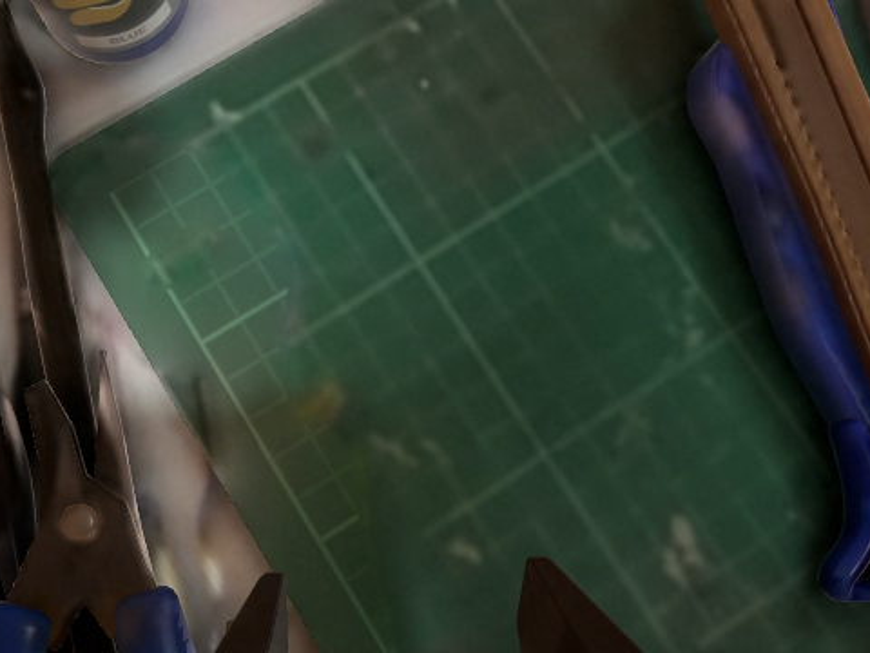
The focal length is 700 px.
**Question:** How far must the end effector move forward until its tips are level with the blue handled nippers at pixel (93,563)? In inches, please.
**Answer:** 1.0 inches in the pointing direction.

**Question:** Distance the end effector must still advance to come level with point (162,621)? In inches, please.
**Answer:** I'd say 0.8 inches.

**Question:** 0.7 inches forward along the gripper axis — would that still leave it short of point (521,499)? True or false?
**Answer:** true

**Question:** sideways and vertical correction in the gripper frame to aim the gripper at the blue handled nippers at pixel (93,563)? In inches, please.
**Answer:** It's 2.3 inches left and 0.9 inches down in the gripper's frame.

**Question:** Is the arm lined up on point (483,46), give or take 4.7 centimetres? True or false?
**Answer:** false

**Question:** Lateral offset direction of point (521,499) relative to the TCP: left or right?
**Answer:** Looks like right.

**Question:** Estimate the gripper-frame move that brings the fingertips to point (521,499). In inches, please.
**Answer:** In the tool frame, the offset from the fingertips to point (521,499) is 1.1 inches right, 0.8 inches down and 1.7 inches forward.

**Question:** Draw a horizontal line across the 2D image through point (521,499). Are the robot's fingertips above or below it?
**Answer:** The robot's fingertips appear below point (521,499) in the 2D image.

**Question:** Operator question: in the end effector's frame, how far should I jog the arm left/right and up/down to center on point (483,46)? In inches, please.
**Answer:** To center point (483,46) on the tool axis, the gripper moves 0.9 inches right and 2.5 inches up.

